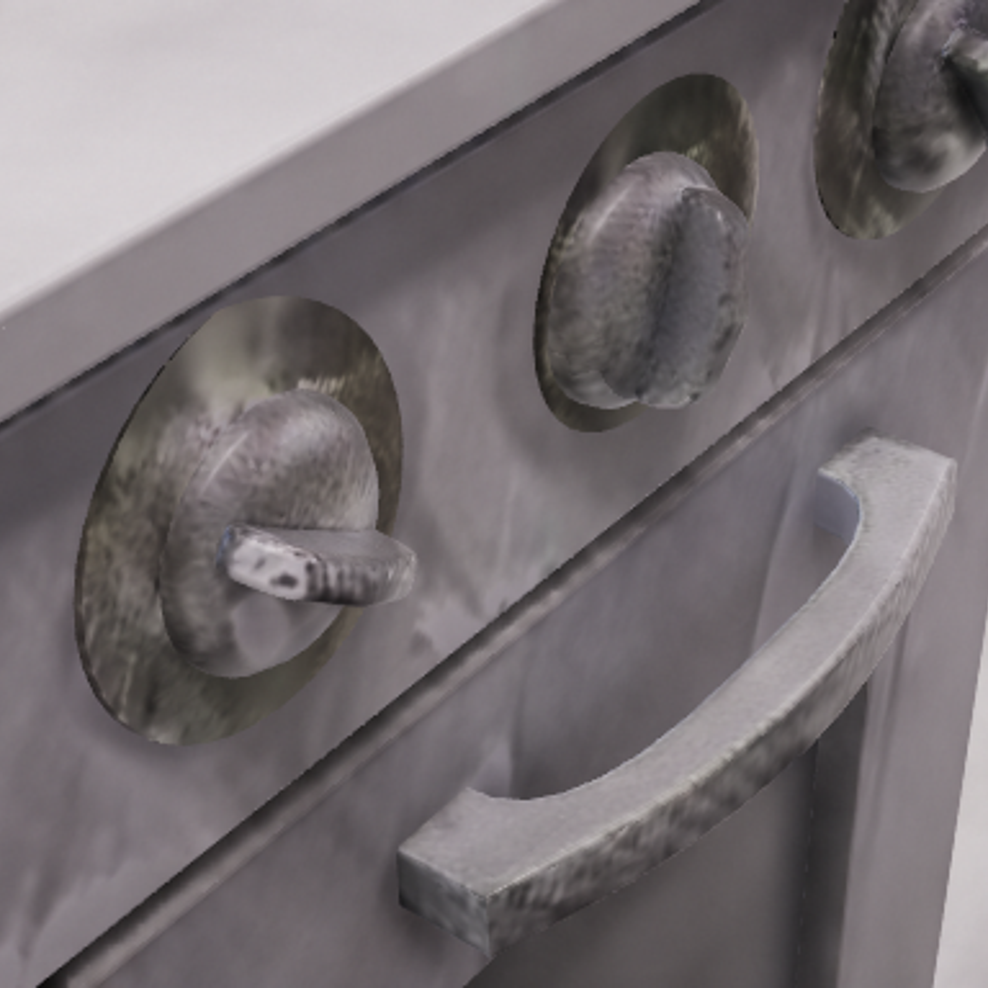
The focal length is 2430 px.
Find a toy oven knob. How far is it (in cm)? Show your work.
Pixel: (639, 320)
Edge pixels: (645, 403), (653, 152)
Size in pixels = √((653 - 645)² + (403 - 152)²) = 251 px
True size ≈ 3.4 cm
Depth = focal length · true size / size in pixels = 2430 · 3.4 / 251 = 32.9 cm
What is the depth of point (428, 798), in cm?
33.3
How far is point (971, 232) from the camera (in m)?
0.414
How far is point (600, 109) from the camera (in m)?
0.307
